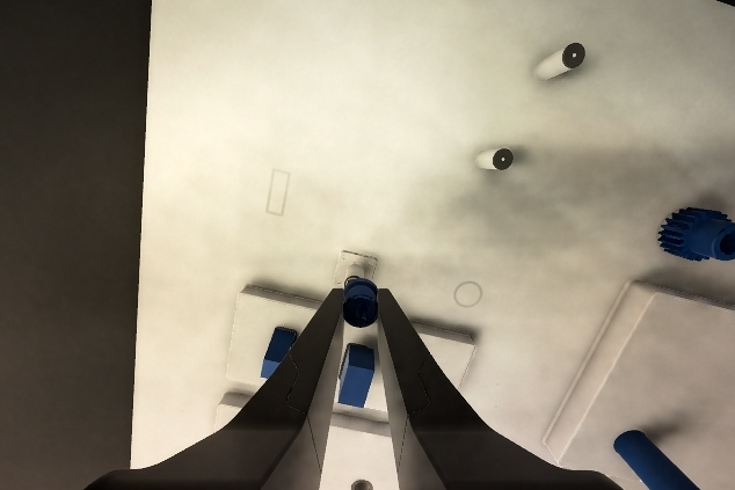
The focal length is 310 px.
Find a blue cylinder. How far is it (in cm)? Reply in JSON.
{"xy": [674, 489], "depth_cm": 13.2}
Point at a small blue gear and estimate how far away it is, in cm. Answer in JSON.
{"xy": [719, 236], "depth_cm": 12.2}
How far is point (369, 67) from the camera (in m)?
0.123
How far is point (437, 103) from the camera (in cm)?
12.7
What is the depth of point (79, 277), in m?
0.155
